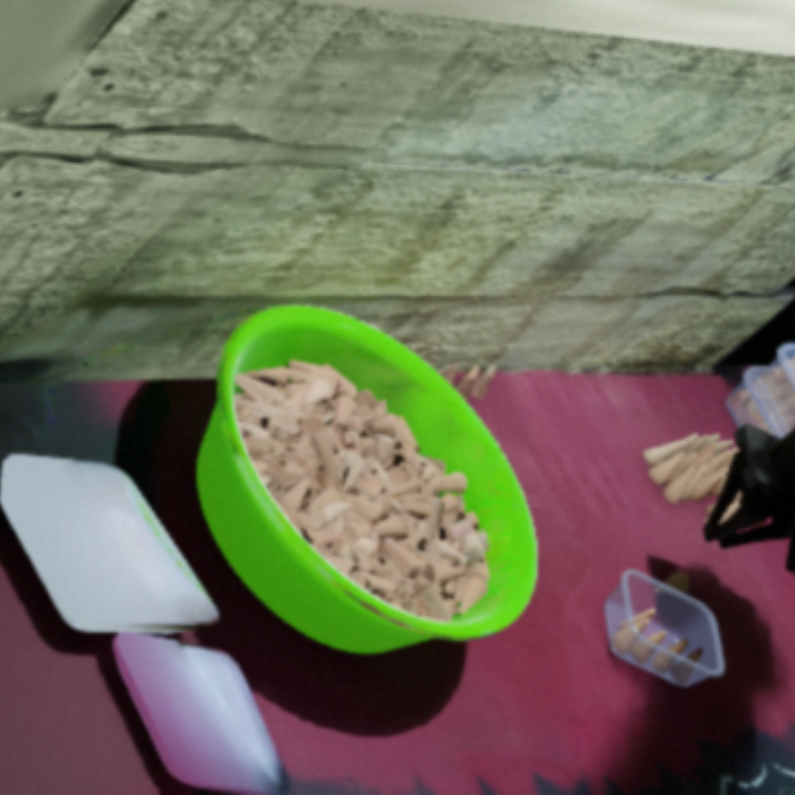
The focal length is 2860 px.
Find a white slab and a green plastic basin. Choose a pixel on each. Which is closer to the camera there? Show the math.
White slab: pixel (118, 583), depth ≈ 197.2 cm
Green plastic basin: pixel (493, 482), depth ≈ 224.6 cm
Depths: 197.2 < 224.6
Closer: white slab
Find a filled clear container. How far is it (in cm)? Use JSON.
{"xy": [789, 403], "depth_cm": 266.0}
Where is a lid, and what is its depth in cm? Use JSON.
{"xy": [199, 726], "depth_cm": 196.1}
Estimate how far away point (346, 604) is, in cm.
205.7
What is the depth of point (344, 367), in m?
2.25
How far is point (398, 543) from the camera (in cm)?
215.7
